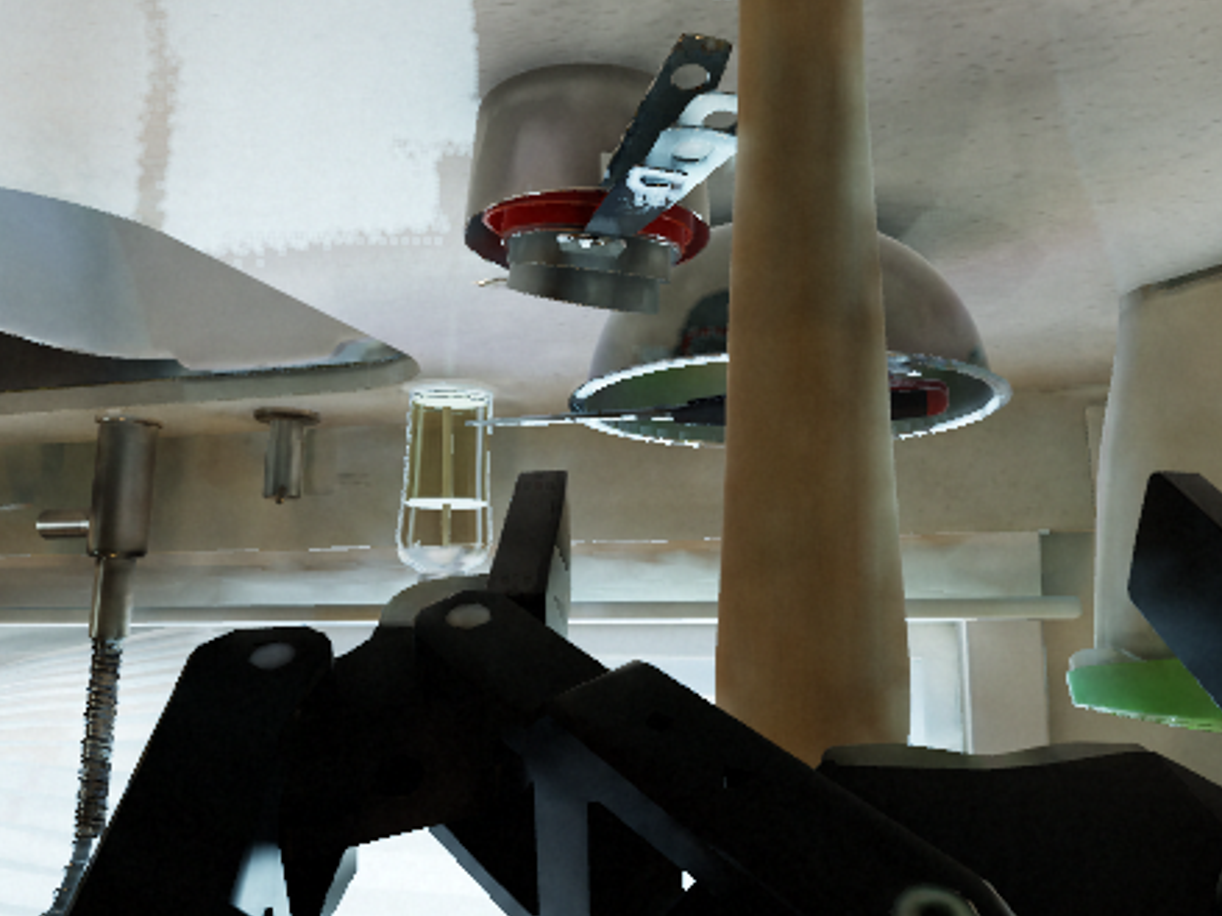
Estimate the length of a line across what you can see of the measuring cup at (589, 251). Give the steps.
Physical size ≈ 5.4 cm
Opposite edges: (510, 242), (670, 262)
Size in pixels = sqrt((670 - 510)^2 + (262 - 242)^2) = 161 px
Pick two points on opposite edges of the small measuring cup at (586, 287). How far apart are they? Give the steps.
Physical size ≈ 5.1 cm
Opposite edges: (507, 276), (659, 298)
Size in pixels = sqrt((659 - 507)^2 + (298 - 276)^2) = 154 px
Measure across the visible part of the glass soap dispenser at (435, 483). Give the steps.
Physical size ≈ 6.0 cm
Opposite edges: (404, 483), (489, 483)
Size in pixels = 489 - 404 = 85 px
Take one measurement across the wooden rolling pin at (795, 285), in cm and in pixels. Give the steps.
Physical size ≈ 3.1 cm
Opposite edges: (729, 285), (882, 285)
Size in pixels = 882 - 729 = 153 px
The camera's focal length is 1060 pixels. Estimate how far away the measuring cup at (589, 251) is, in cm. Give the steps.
Depth = focal length * physical size / size in pixels = 1060 * 5.4 / 161 = 35.6 cm
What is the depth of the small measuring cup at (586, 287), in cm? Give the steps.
Depth = focal length * physical size / size in pixels = 1060 * 5.1 / 154 = 35.1 cm
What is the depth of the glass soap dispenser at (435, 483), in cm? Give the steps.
Depth = focal length * physical size / size in pixels = 1060 * 6.0 / 85 = 74.8 cm
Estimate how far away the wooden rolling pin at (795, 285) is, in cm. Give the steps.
Depth = focal length * physical size / size in pixels = 1060 * 3.1 / 153 = 21.5 cm
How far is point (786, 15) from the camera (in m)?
0.225
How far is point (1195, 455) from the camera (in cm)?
50.5
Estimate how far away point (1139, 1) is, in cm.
30.4
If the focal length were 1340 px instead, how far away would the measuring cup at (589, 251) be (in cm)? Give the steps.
Depth = focal length * physical size / size in pixels = 1340 * 5.4 / 161 = 44.9 cm
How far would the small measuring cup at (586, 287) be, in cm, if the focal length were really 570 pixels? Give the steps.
Depth = focal length * physical size / size in pixels = 570 * 5.1 / 154 = 18.9 cm
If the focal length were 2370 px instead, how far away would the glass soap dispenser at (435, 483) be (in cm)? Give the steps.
Depth = focal length * physical size / size in pixels = 2370 * 6.0 / 85 = 167.3 cm
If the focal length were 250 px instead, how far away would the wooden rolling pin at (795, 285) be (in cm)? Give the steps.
Depth = focal length * physical size / size in pixels = 250 * 3.1 / 153 = 5.1 cm
